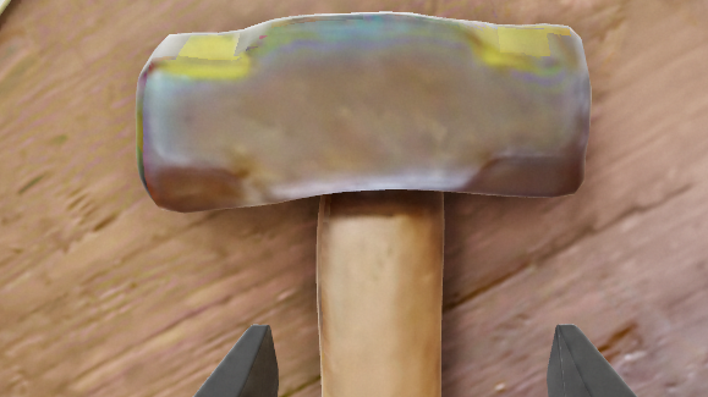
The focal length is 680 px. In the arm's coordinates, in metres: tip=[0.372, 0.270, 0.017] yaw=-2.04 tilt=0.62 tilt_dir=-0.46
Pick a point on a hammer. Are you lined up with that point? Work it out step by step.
Hammer: pixel (218, 145)
Going straight down, the gripper lands at: (412, 299)
Error right in the image ≈ -0.041 m
Error up in the image ≈ 0.034 m
Image right, in the arm's axes = (cos(yaw), sin(yaw)) = (cos(-2.04), sin(-2.04)) = (-0.452, -0.892)
Image up, in the arm's axes = (-sin(yaw), cos(yaw)) = (0.892, -0.452)
Move = error right × image right + error up × image up = -0.041 × (-0.452, -0.892) + 0.034 × (0.892, -0.452) = (0.049, 0.021) m
New position = tip + move = (0.372, 0.270) + (0.049, 0.021) = (0.421, 0.291) m
Distance to move = √(0.049² + 0.021²) = 0.053 m
Lined up (within 0.02 m)? 0.053 ≥ 0.02, so no
